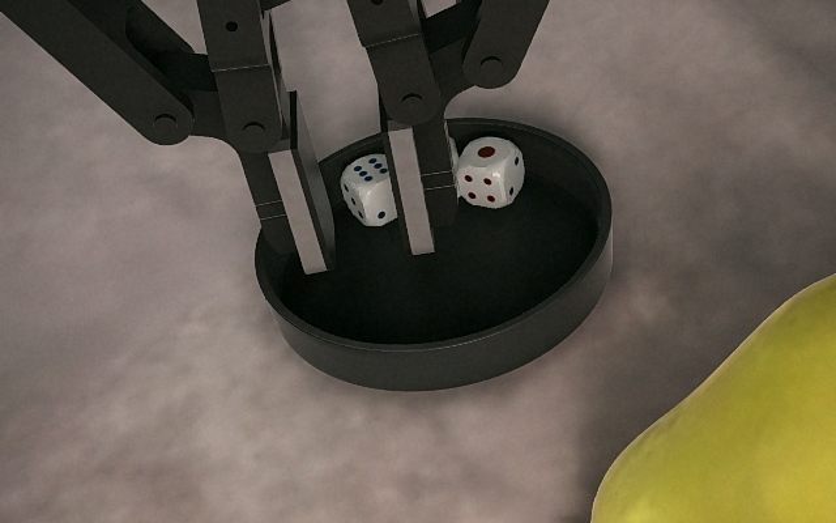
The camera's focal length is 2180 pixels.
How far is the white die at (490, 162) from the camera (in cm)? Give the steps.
Real size ≈ 1.7 cm
Opposite edges: (490, 137), (490, 207)
Size in pixels = 207 − 137 = 70 px
Depth = focal length × real size ÷ size in pixels = 2180 × 1.7 ÷ 70 = 52.9 cm
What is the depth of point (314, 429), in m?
0.473
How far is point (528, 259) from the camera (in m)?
0.502
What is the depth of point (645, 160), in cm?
52.4
